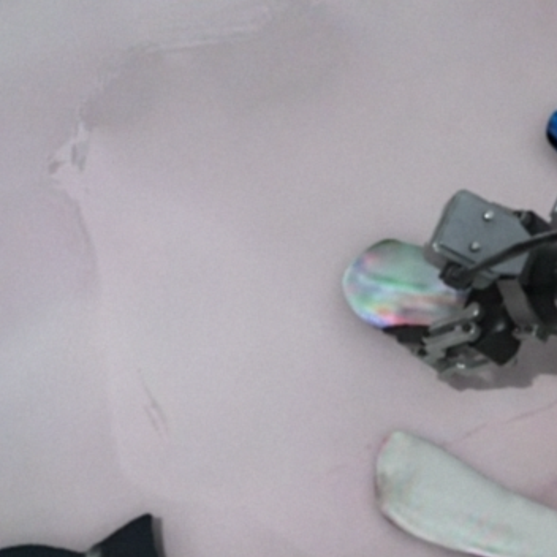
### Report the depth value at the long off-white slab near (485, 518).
72.7 centimetres

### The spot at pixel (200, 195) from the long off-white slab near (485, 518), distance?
31.0 centimetres

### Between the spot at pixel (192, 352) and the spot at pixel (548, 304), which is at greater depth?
The spot at pixel (192, 352)

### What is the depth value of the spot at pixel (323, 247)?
83.8 centimetres

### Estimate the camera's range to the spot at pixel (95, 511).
77.1 centimetres

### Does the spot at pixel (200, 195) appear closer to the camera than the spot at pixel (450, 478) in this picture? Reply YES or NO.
NO

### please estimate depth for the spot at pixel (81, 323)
83.3 centimetres

